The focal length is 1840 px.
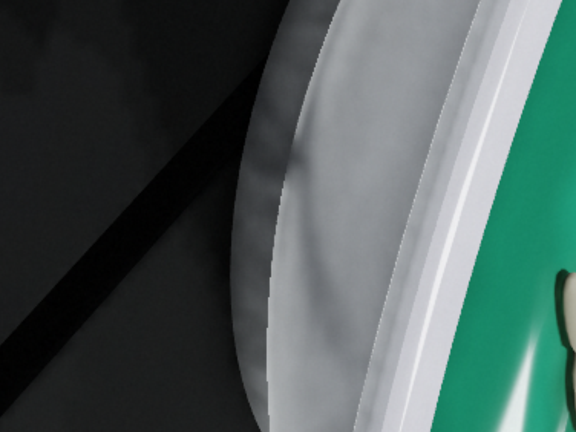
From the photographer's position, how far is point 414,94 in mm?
111

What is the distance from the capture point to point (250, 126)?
0.473 feet

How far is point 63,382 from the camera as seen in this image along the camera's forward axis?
0.451 ft

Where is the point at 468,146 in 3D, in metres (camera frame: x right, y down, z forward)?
(0.008, -0.003, 0.079)

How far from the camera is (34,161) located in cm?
12.8

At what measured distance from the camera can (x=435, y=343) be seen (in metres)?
0.081

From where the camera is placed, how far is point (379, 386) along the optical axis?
0.081 metres

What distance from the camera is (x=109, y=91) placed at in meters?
0.132

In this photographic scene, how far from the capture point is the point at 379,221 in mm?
111

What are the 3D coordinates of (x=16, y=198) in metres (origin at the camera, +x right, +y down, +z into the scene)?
(-0.018, -0.001, 0.127)

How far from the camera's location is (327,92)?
124 millimetres
